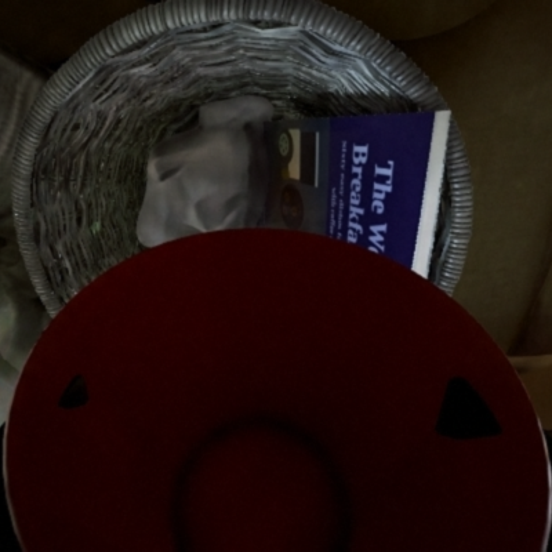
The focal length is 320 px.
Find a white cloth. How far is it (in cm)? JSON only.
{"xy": [204, 188], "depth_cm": 29.7}
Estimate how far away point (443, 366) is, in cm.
6.9
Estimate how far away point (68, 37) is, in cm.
33.1
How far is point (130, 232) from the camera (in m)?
0.314
